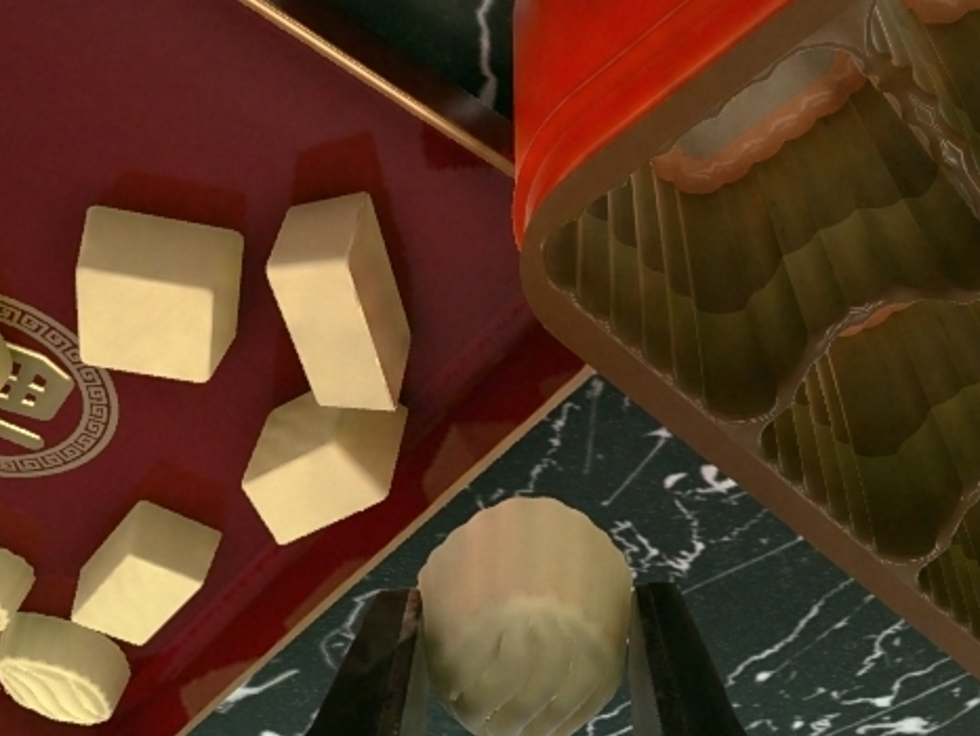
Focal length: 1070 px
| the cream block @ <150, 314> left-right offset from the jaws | left: 0.065 meters |
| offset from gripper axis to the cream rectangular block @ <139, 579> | left: 0.086 meters, then down: 0.047 meters |
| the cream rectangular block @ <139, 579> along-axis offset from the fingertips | 0.089 meters |
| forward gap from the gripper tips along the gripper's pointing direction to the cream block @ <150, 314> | 0.061 meters |
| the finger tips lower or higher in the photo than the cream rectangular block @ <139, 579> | lower |
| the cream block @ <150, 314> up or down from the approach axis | up |
